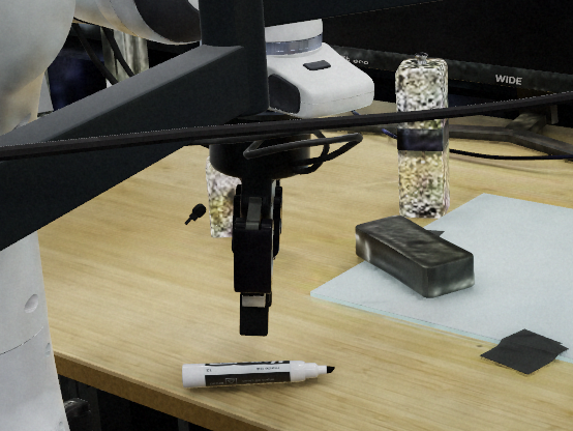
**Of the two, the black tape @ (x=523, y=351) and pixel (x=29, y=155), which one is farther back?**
black tape @ (x=523, y=351)

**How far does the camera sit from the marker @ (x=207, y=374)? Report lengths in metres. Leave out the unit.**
0.976

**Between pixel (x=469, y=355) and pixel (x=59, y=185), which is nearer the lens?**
pixel (x=59, y=185)

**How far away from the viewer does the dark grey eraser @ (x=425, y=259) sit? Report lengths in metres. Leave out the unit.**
1.115

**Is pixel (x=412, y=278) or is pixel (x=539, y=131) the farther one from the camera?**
pixel (x=539, y=131)

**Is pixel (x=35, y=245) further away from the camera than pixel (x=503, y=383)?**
Nope

